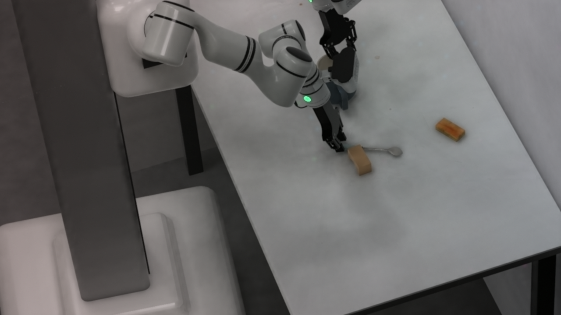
(1) Need depth of the light brown block at x=363, y=169 from the camera.
Solution: 4.48 meters
(2) Estimate the distance between the camera and the surface at x=90, y=232.
Solution: 4.64 meters
(3) Estimate the camera's range to the orange-brown block at x=452, y=129.
Solution: 4.53 meters
(4) What's the depth to the surface at x=553, y=88?
Solution: 4.20 meters
(5) Which lies at a shorter distance from the camera: the surface at x=81, y=306 or the surface at x=168, y=12?
Solution: The surface at x=168, y=12
(6) How far from the camera would you say the surface at x=157, y=310 is?
Solution: 4.79 meters
(7) the depth at the surface at x=221, y=152?
Solution: 4.58 meters
